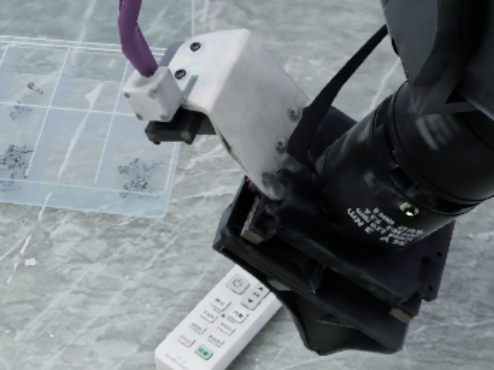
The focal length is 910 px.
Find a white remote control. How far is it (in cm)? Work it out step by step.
Position in the image: (215, 339)
Endpoints: (192, 310), (238, 354)
Size in pixels = √((238 − 192)² + (354 − 310)²) = 64 px
Actual size ≈ 3.9 cm
Distance = focal length × actual size / size in pixels = 910 × 3.9 / 64 = 55.5 cm
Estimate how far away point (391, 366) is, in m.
0.555
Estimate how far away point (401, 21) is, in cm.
28.9
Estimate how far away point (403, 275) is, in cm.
40.1
